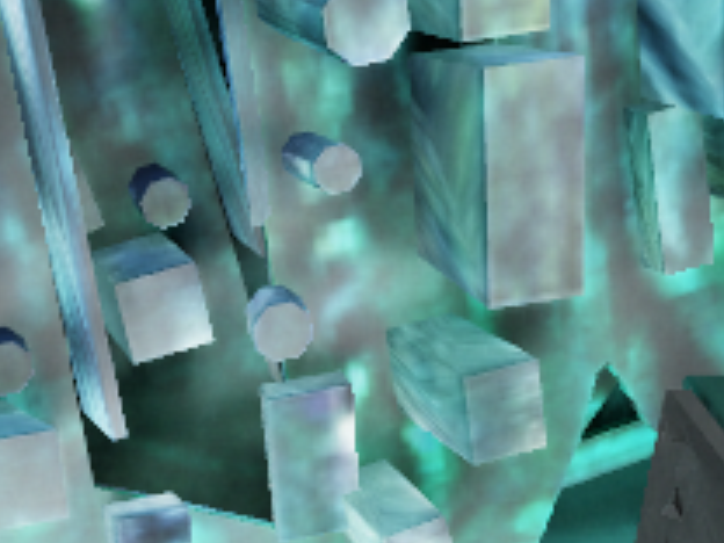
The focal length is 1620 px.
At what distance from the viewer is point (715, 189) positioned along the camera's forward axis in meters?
0.168

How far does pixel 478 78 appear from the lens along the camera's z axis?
0.476ft

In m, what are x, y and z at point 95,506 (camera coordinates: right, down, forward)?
(-0.026, 0.023, 0.160)

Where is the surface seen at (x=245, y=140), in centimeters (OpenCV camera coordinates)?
(-1.1, -1.2, 15.5)

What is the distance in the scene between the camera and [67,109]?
0.545ft

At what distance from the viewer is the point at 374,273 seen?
0.163m

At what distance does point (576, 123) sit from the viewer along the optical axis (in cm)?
14.8

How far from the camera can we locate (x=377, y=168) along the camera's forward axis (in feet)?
0.527

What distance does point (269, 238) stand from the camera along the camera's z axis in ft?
0.521

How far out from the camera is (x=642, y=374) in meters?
0.176

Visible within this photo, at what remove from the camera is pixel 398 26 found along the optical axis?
0.465 feet

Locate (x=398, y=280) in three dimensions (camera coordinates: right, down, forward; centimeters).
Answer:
(0.3, 0.1, 16.4)
